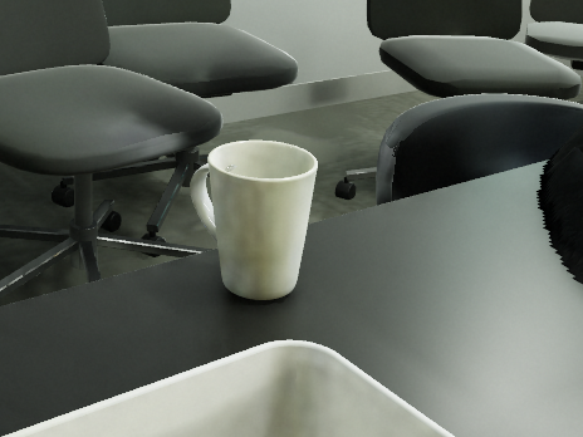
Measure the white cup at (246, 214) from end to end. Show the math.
Physical span ≈ 12.3 cm
Endpoints: (233, 292), (259, 140)
Span in pixels = √((259 − 233)² + (292 − 140)²) = 154 px
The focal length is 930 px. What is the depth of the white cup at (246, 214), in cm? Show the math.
Depth = focal length × physical span ÷ span in pixels = 930 × 12.3 ÷ 154 = 74.3 cm
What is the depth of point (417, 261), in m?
0.828
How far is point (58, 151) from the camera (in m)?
1.668
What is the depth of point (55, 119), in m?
1.765
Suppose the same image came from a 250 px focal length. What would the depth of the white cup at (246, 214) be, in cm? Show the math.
Depth = focal length × physical span ÷ span in pixels = 250 × 12.3 ÷ 154 = 20.0 cm
